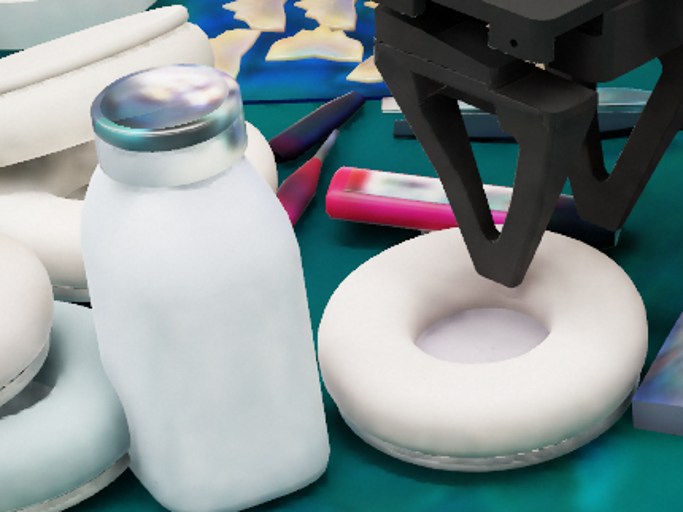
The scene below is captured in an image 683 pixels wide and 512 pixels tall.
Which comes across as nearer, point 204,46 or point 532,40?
point 532,40

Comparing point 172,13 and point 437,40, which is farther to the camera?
point 172,13

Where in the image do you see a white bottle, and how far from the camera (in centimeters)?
[156,290], 135.1 centimeters

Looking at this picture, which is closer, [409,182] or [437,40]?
[437,40]

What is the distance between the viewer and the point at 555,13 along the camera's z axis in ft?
4.435

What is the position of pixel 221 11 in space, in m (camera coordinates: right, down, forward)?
(-0.039, -0.079, 1.609)

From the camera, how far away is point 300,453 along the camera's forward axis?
1.388m

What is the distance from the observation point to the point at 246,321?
4.467 feet

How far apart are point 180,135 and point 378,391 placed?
0.339 feet

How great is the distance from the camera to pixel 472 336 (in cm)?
143.3

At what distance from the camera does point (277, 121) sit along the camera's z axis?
1.556 metres

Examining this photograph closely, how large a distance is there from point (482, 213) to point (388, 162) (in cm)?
11.5

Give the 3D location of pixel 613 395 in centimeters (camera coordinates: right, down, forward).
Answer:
(7.7, 3.9, 139.7)

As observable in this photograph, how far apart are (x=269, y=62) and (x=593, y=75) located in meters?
0.226

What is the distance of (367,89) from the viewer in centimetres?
156.3

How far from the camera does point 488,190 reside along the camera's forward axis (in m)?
1.489

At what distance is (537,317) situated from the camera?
4.709ft

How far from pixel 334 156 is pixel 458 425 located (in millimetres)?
175
